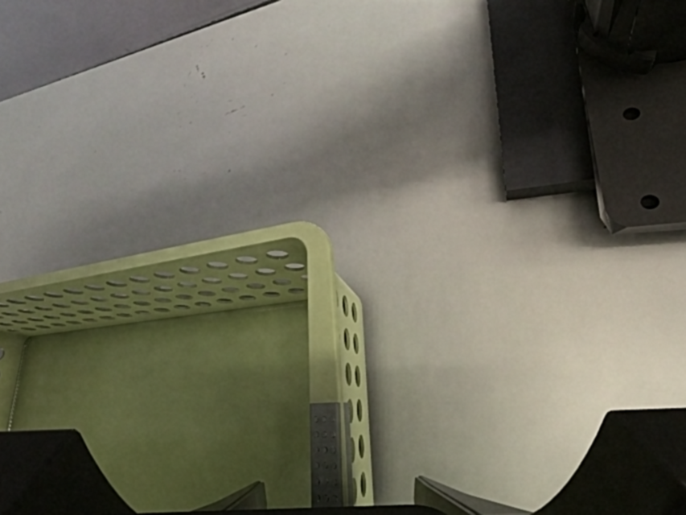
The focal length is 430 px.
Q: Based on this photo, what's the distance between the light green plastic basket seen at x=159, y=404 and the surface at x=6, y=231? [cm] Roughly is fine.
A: 25 cm.
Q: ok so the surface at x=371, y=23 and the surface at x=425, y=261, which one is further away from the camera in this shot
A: The surface at x=371, y=23.
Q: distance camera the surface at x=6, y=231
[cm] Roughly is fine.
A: 37 cm.
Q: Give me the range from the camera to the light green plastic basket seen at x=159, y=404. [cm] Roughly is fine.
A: 25 cm.
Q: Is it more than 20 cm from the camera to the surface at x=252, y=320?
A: Yes.
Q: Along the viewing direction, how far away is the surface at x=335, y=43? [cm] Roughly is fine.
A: 29 cm.
